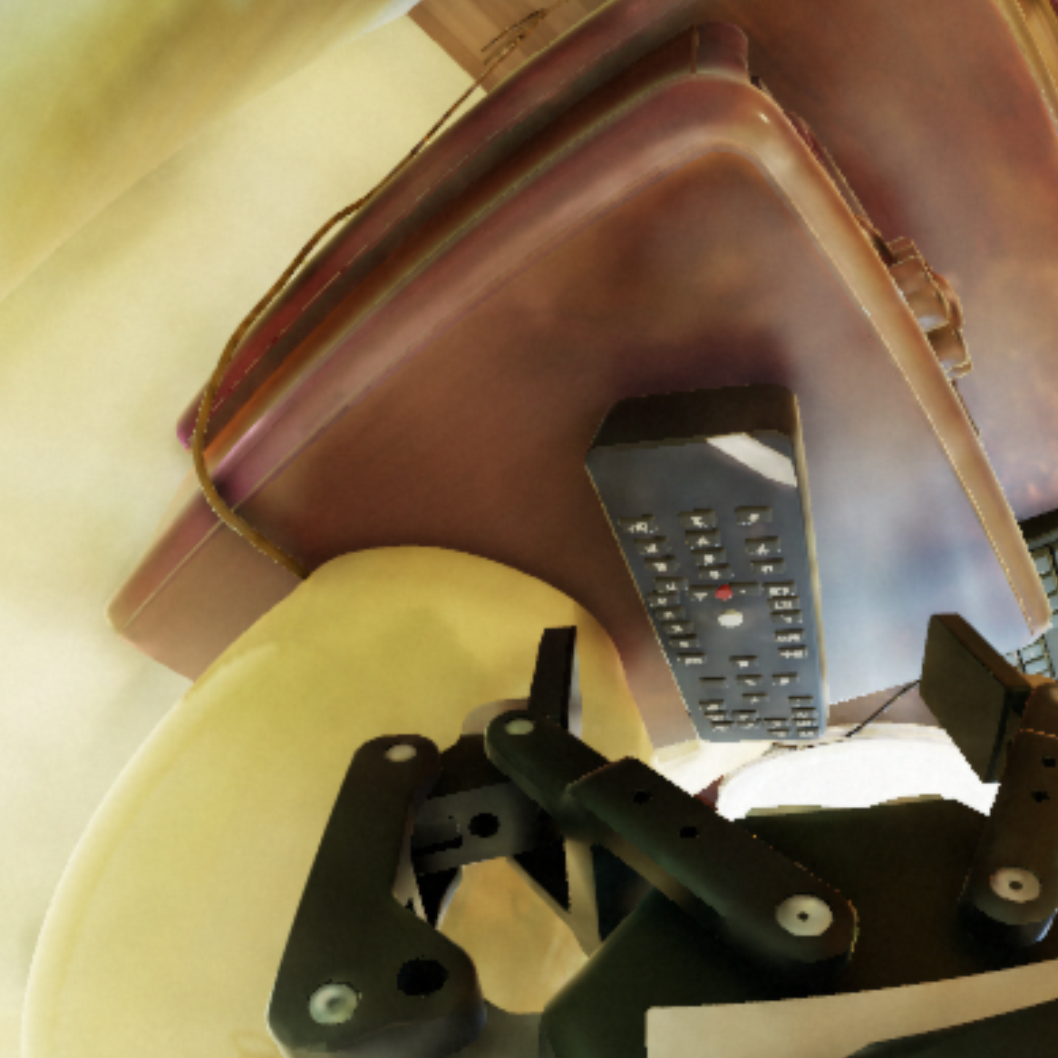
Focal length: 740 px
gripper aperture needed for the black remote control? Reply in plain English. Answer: Best guess: 53 mm.
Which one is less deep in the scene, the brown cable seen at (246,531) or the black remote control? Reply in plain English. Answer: The black remote control is closer to the camera.
